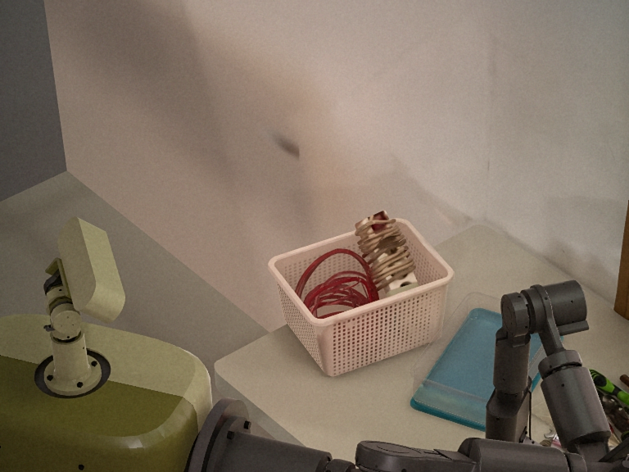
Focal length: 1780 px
What depth would a depth sensor at the camera report for the blue plastic container at (438, 414)?
1. 8.69 metres
2. 1.60 metres
3. 2.82 metres
4. 4.95 metres
3
The power strip at (376, 230) is less than 7 metres from camera, true?
1. No
2. Yes
2
Could you tell me how far apart the blue plastic container at (438, 414) and point (189, 386) really are?
1. 1.66 metres
2. 0.80 metres
2
Say the depth of the red cable coil at (369, 285).
1. 2.98 metres
2. 1.80 metres
3. 1.08 metres
1
Could you estimate how far point (21, 423) is from the camera?
1. 2.07 metres
2. 1.14 metres
3. 3.75 metres
4. 6.79 metres
1
